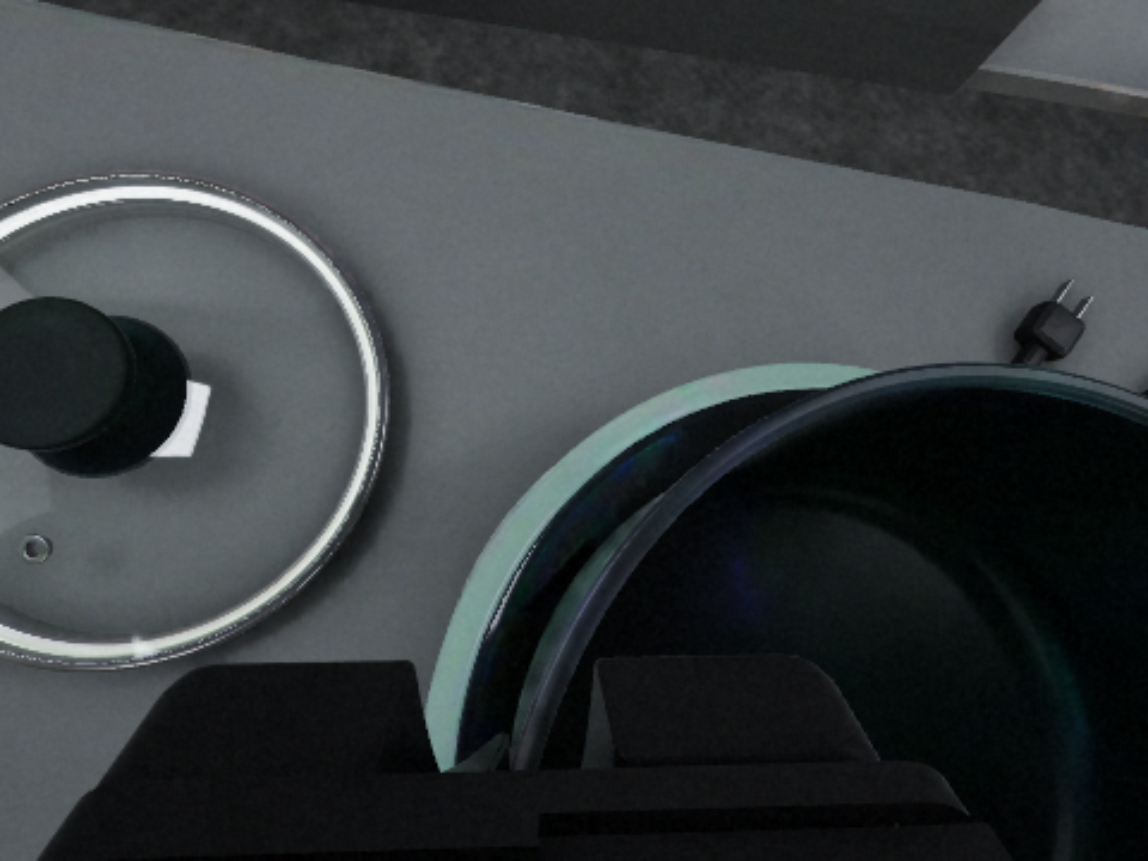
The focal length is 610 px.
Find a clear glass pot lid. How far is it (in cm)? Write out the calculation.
Pixel: (180, 417)
Edge pixels: (111, 172), (111, 672)
Size in pixels = 672 - 172 = 500 px
True size ≈ 19.6 cm
Distance = focal length × true size / size in pixels = 610 × 19.6 / 500 = 23.9 cm
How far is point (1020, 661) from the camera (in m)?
0.20
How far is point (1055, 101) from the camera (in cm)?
131.0
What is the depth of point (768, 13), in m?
1.12
